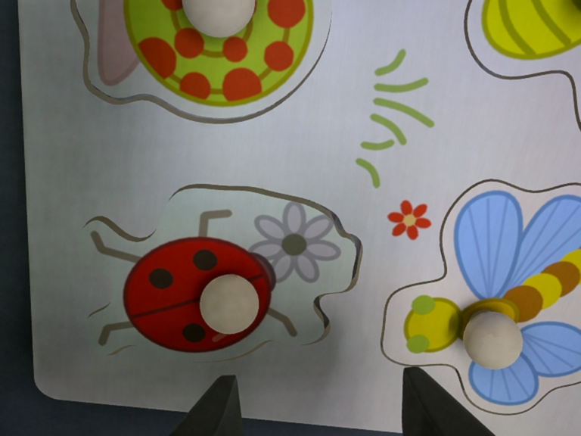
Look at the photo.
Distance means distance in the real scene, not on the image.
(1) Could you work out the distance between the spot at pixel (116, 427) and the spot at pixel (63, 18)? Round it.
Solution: 4 inches
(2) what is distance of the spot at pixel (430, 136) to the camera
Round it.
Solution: 5 inches
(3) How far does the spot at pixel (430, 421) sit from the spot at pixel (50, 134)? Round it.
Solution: 4 inches
